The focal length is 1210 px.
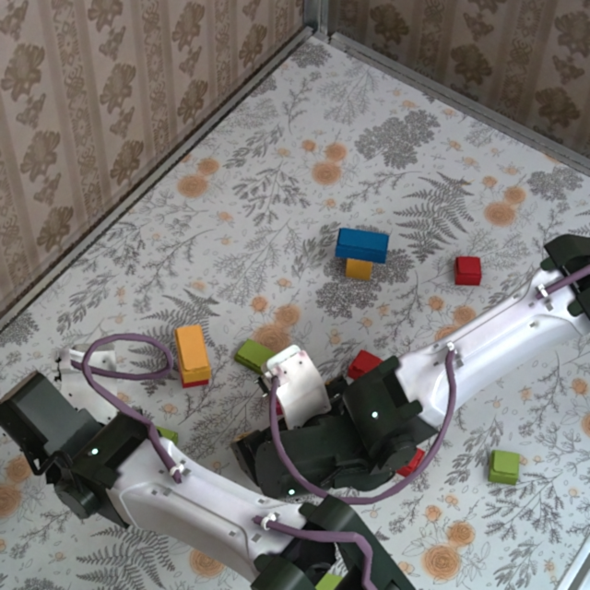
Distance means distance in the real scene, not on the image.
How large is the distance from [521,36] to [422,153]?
0.210 metres

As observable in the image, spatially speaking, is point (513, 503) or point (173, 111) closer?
point (513, 503)

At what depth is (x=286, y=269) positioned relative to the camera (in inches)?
60.66

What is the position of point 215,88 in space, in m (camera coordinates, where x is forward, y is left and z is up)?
(1.721, 0.114, 0.294)

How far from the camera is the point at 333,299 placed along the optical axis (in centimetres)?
151.6

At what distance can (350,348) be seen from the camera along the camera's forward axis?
1474 mm

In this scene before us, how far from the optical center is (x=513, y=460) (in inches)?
53.73

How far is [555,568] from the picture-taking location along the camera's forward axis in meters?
1.316

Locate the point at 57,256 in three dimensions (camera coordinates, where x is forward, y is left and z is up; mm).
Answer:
(1580, 311, 50)

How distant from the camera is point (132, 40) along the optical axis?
147.6 cm

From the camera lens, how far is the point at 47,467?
101.3 cm

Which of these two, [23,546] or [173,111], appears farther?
[173,111]

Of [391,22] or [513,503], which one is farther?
[391,22]

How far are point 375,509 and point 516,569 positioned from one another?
0.166 m

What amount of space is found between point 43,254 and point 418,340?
0.490 m

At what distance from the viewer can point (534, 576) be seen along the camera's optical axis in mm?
1310

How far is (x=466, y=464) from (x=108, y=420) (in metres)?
0.450
